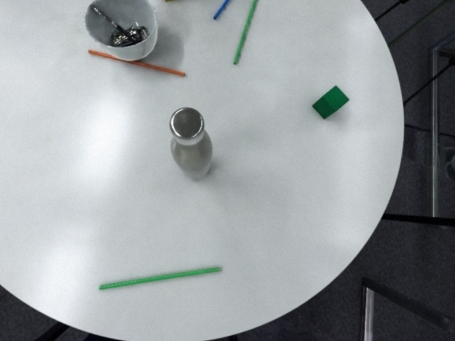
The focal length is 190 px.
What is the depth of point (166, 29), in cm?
51.6
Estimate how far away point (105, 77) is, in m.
0.48
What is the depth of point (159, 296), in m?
0.40
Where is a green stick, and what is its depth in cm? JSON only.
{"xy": [140, 281], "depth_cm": 39.3}
